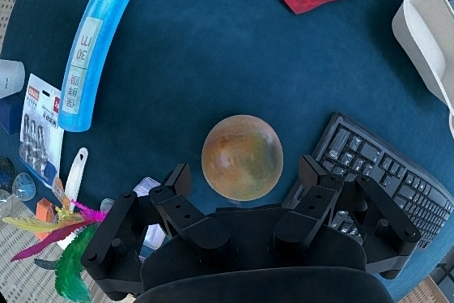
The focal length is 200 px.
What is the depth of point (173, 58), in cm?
17.9
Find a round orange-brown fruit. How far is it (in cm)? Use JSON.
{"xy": [238, 164], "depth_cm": 14.7}
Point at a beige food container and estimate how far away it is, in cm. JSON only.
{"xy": [422, 26], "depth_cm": 16.6}
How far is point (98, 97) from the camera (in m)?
0.185
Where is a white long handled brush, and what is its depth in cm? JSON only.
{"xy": [76, 175], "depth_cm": 19.8}
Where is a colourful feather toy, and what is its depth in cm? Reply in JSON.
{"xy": [73, 222], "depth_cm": 16.6}
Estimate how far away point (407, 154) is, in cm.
22.5
